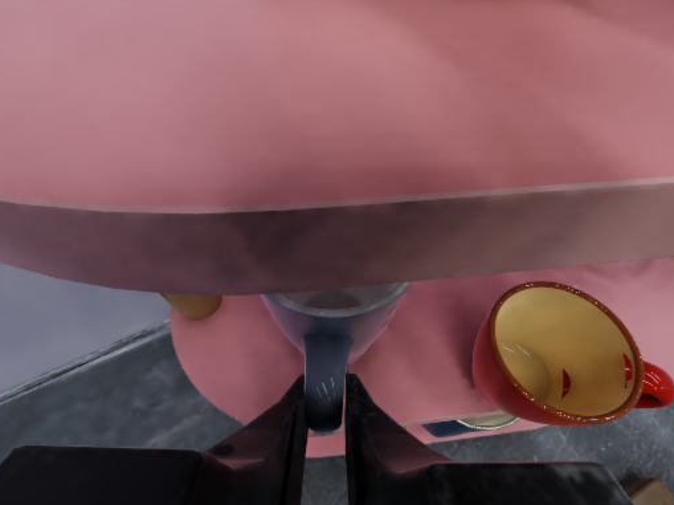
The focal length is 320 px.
> I need to know: is the red cup at pixel (577, 345) over 8 cm from the camera? Format: JSON
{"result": true}
> What's the depth to point (650, 190) in centimetres? Format: JSON
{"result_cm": 3}
> For point (620, 129) and point (616, 453), which is farther from the camera? Format: JSON
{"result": "point (616, 453)"}
> Is point (333, 204) farther from the camera than point (438, 365), or is it the other way around? Format: JSON
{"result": "point (438, 365)"}
> what is distance between point (620, 129) and the red cup at pixel (577, 345)
Report lengths in centimetres. Format: JSON
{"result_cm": 17}
> Order point (416, 428) and point (502, 382) by distance to the camera: which is closest? Format: JSON
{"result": "point (502, 382)"}
